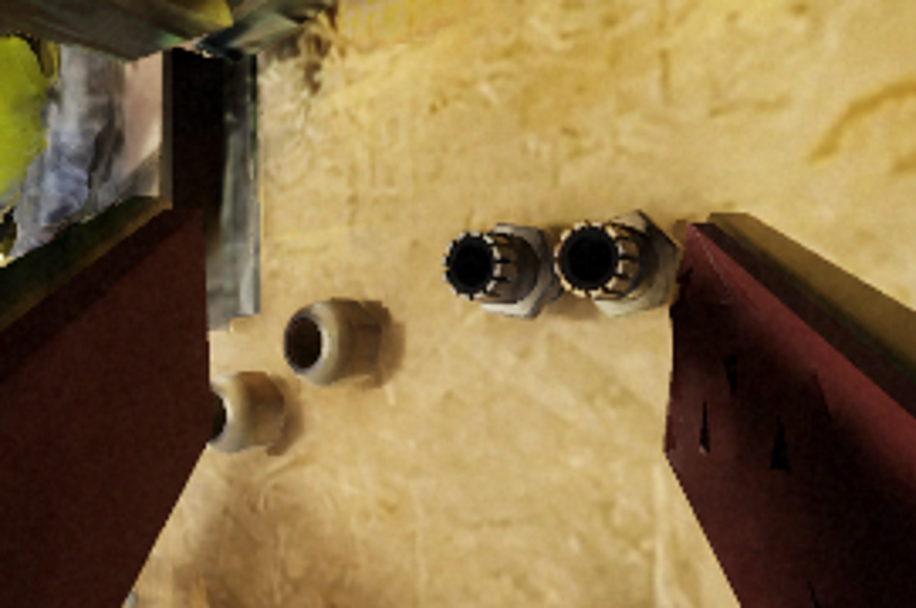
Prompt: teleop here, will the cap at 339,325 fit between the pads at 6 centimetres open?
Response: yes

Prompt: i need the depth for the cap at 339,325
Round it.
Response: 11 inches

